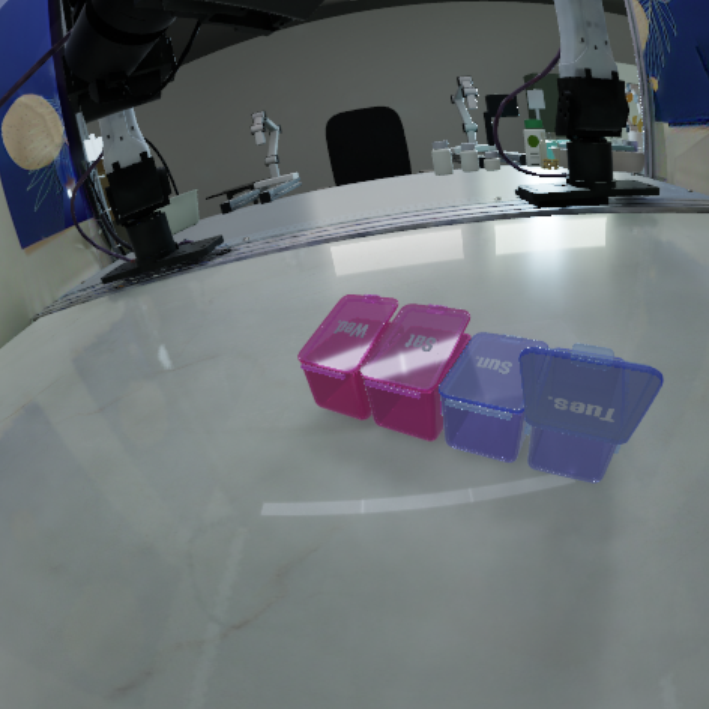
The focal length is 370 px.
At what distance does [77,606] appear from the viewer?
8.1 centimetres

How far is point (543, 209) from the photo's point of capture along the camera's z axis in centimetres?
37.4

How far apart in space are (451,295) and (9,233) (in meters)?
0.741

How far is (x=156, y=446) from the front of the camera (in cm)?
15.1

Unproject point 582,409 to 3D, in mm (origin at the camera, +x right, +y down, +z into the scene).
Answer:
(48, 12, 69)

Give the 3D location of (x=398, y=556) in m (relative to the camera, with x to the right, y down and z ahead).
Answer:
(0.012, 0.056, 0.092)

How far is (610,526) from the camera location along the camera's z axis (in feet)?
0.264

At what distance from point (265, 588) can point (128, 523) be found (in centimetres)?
6.5

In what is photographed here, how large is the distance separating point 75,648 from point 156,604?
0.120 ft

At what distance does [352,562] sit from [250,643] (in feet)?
0.121

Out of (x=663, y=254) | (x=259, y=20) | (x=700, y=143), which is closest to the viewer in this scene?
(x=259, y=20)

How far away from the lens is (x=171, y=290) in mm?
372

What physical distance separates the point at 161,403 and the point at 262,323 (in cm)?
8.8

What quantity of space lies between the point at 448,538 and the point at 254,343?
164 mm

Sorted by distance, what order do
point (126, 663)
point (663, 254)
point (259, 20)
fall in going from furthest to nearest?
point (663, 254), point (259, 20), point (126, 663)

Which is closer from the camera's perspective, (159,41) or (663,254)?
(159,41)

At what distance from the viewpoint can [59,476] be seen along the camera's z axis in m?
0.139

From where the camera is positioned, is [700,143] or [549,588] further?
[700,143]

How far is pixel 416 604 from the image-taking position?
79 millimetres

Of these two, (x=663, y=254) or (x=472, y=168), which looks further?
(x=472, y=168)

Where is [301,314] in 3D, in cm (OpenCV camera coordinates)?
(-3.5, -2.6, 24.2)

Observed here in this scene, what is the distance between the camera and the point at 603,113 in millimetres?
294

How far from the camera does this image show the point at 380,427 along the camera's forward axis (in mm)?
139
